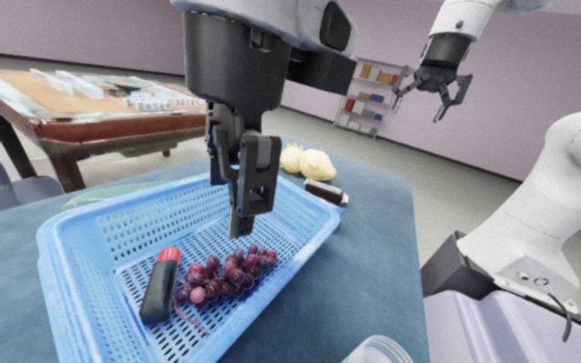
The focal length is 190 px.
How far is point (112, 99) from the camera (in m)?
1.015
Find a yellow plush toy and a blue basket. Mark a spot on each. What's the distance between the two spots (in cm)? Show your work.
Yellow plush toy: pixel (297, 161), depth ~ 65.4 cm
Blue basket: pixel (63, 246), depth ~ 20.2 cm
Gap in the image plane ~ 30.0 cm
Depth gap = 65.4 - 20.2 = 45.2 cm
Straight-line distance = sqrt(gap in the image plane**2 + depth gap**2) = sqrt(30.0**2 + 45.2**2) = 54.2 cm
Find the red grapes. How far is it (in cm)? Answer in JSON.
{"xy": [201, 298], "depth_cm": 24.9}
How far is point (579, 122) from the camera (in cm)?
37.0
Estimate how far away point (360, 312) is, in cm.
31.3
